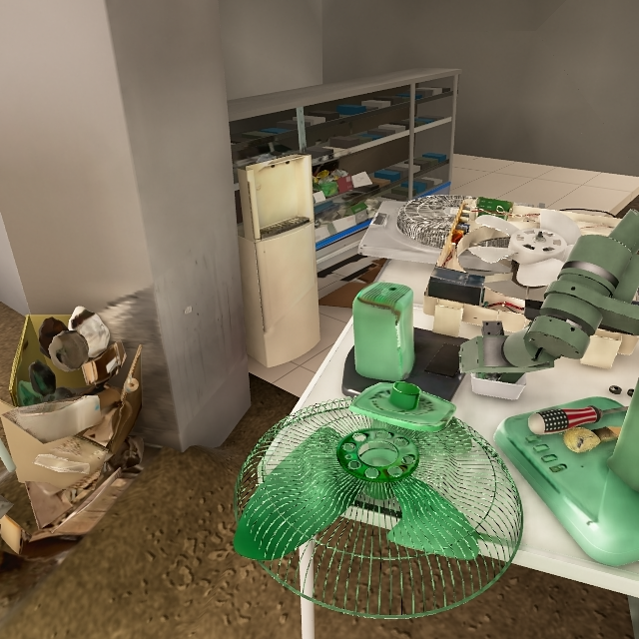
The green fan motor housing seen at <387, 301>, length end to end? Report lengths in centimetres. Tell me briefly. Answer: close to 16.9 cm
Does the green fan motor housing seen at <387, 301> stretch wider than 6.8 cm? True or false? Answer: true
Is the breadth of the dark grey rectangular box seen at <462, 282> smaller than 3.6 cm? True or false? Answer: false
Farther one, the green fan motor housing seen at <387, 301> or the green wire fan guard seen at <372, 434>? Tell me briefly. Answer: The green fan motor housing, it's more distant.
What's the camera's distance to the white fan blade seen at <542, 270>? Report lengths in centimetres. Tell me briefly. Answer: That's 103.9 cm.
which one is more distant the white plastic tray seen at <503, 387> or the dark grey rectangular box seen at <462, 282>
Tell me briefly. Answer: Looks like the dark grey rectangular box.
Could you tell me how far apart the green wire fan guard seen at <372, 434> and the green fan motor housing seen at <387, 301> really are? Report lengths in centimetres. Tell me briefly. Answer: Roughly 24.6 cm.
